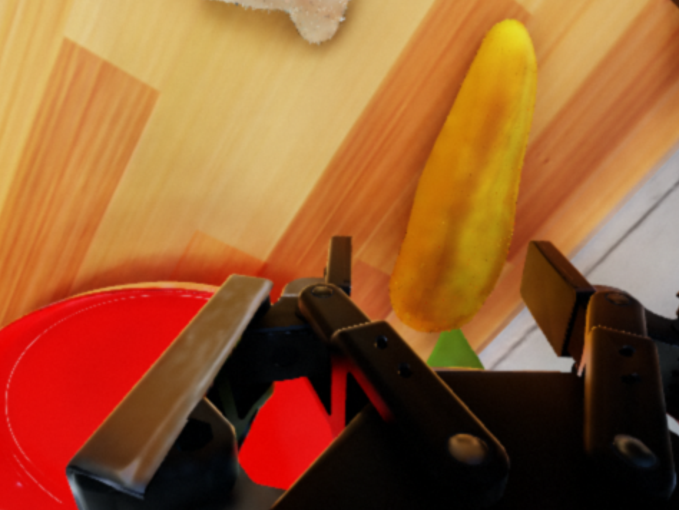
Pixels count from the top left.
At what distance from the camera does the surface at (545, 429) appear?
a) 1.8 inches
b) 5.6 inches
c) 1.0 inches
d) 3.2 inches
d

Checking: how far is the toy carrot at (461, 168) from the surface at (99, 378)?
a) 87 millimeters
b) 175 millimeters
b

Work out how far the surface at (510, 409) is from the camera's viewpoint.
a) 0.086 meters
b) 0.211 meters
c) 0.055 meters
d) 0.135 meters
a

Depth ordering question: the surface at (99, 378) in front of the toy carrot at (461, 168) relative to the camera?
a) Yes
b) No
b

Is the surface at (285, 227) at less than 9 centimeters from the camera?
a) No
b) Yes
a

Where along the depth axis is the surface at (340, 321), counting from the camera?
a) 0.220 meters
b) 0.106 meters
b

